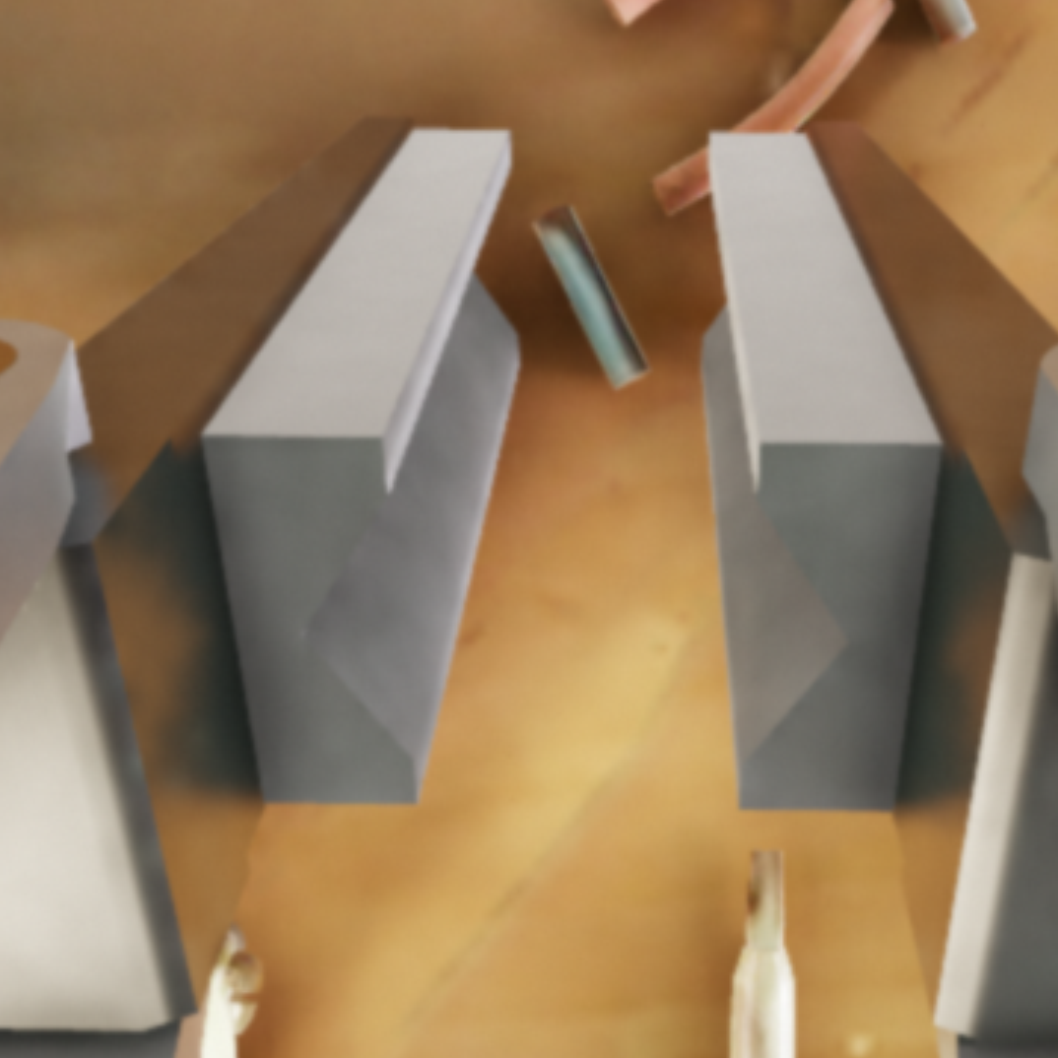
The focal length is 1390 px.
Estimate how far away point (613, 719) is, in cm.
12.3
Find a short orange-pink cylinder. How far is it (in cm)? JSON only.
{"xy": [790, 116], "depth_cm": 11.5}
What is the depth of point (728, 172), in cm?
9.8
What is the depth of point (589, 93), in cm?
11.9
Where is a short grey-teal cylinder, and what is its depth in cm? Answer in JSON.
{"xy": [568, 264], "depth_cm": 11.6}
